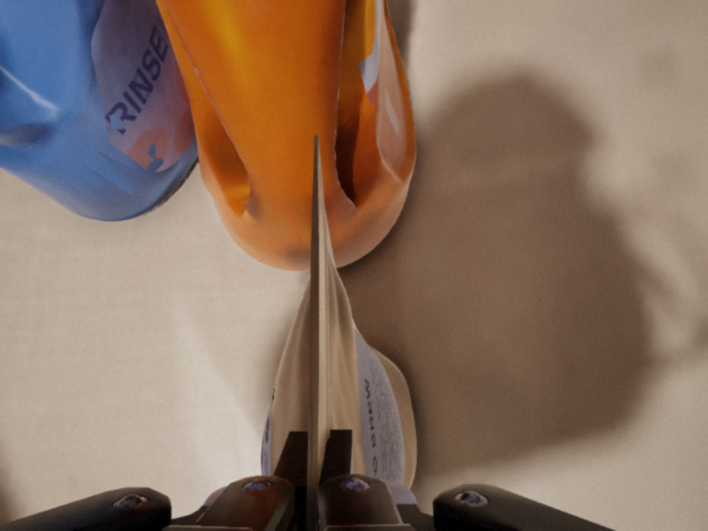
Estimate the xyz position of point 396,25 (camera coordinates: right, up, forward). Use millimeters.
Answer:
(32, 178, 370)

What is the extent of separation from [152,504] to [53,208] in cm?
32.8

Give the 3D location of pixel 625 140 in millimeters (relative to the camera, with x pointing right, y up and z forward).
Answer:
(189, 87, 347)

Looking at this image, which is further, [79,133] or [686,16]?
[686,16]

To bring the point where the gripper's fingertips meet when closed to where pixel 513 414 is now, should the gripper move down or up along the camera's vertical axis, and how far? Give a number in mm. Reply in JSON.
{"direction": "down", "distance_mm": 40}

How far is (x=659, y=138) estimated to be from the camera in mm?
347

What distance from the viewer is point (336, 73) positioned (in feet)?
0.55

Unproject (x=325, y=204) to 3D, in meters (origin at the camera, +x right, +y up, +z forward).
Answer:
(-0.012, 0.027, 0.217)

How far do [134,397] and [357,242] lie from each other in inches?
6.81

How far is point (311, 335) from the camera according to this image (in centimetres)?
9.2

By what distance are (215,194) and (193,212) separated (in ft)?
0.25

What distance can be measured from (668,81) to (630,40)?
0.136ft

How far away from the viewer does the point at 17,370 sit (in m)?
0.32

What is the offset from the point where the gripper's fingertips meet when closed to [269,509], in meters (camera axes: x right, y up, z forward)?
(-0.005, 0.017, -0.052)

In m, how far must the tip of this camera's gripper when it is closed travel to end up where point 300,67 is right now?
0.12

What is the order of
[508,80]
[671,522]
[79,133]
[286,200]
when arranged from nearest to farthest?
[286,200] → [79,133] → [671,522] → [508,80]

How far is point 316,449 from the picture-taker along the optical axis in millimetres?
87

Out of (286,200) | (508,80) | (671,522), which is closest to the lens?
(286,200)

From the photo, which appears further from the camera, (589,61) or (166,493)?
(589,61)

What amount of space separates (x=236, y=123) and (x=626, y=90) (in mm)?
307

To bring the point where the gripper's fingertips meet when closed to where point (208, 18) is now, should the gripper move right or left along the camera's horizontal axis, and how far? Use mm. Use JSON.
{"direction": "left", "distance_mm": 34}

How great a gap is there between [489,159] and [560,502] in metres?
0.22

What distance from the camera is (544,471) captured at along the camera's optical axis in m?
0.30

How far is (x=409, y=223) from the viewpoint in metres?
0.34

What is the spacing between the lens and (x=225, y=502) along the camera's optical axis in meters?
0.08

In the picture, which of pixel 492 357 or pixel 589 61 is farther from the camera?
pixel 589 61

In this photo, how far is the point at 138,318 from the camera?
1.067 ft
